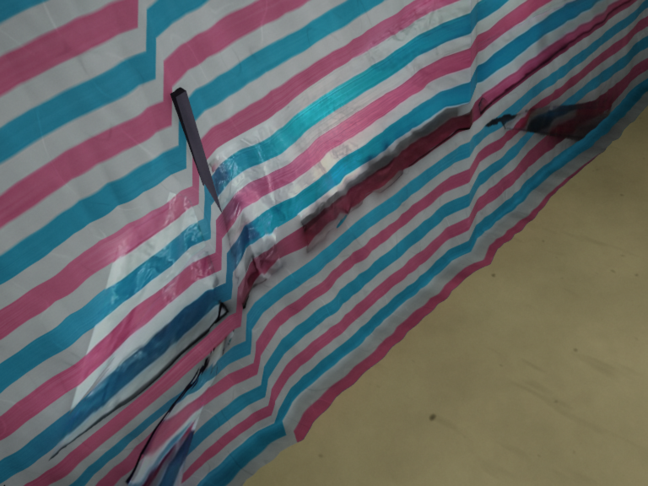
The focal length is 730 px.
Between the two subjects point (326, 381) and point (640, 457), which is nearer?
point (640, 457)

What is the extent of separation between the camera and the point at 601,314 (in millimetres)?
2957

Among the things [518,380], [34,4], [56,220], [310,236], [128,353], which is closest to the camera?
[34,4]

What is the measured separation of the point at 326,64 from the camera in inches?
84.39

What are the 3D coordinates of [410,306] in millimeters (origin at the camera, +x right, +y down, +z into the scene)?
(369, 272, 3106)

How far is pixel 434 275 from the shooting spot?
320.8 cm

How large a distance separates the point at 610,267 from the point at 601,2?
3.772 feet

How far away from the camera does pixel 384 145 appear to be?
2519mm

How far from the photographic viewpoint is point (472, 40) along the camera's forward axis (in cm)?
256.2

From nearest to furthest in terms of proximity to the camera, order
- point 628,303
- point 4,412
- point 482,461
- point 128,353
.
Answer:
point 4,412
point 128,353
point 482,461
point 628,303

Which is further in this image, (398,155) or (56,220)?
(398,155)

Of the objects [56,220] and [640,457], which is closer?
[56,220]

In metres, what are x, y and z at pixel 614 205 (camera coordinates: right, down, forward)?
(1.348, -0.174, 3.379)

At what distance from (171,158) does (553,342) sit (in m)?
1.768

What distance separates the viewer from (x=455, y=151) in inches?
111.63

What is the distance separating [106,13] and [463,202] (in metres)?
1.862

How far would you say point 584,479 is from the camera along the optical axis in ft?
8.148

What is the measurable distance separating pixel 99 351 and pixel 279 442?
0.979 metres

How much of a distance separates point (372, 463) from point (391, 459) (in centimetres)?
7.2

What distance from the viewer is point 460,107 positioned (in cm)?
271.9

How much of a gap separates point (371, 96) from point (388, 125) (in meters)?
0.161

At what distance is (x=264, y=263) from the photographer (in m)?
2.324

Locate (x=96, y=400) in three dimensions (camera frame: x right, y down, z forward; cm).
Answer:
(-63.9, 44.2, 204.8)
